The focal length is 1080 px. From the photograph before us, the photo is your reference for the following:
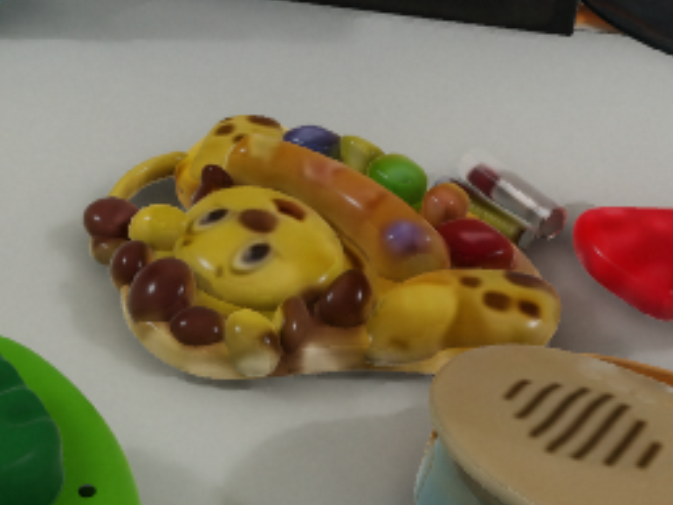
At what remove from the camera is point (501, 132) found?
19.17 inches

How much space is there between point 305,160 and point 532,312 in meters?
0.098

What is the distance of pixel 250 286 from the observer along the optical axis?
0.340 meters

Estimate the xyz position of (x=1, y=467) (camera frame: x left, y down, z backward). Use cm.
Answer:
(7.0, 4.5, -21.8)

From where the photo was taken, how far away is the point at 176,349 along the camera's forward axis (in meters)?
0.328

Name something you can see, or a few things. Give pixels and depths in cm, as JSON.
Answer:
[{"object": "yellow lion toy", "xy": [391, 249], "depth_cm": 35.6}]

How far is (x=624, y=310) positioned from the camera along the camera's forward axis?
1.264 feet

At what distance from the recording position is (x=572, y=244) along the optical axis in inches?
16.41

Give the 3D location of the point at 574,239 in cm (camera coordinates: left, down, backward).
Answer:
(-8.5, -0.4, -40.7)

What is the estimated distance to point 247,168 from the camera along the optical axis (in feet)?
1.296

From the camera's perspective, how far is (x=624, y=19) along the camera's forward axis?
596 millimetres

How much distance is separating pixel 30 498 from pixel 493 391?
120 mm

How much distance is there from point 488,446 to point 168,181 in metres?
0.211

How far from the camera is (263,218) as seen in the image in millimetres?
357
